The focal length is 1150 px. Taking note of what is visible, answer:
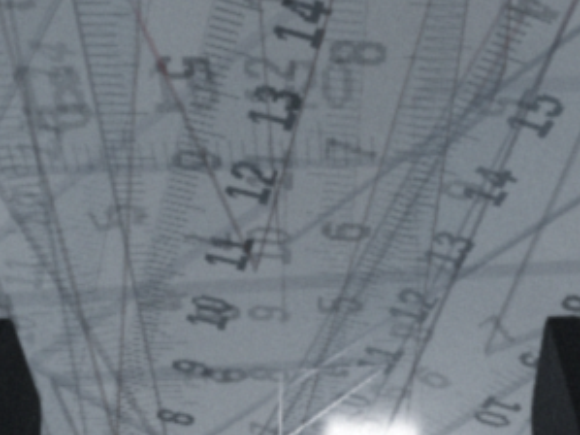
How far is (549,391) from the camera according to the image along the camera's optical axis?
0.092 m

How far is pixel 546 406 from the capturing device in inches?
3.71

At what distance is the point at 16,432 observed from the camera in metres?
0.098

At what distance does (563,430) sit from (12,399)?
0.045m

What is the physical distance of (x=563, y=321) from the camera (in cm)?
9.1

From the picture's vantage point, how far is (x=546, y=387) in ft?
0.309

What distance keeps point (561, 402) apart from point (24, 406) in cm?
4.5

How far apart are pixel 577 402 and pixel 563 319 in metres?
0.012

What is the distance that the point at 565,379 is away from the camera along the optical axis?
8.4cm

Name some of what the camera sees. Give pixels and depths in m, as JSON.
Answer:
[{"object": "clear set square", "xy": [96, 96], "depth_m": 0.085}]

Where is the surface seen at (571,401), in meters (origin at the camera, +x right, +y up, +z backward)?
(0.020, -0.013, -0.082)

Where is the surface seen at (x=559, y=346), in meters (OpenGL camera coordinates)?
(0.021, -0.010, -0.088)

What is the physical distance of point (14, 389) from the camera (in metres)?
0.098

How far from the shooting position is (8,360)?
96 mm
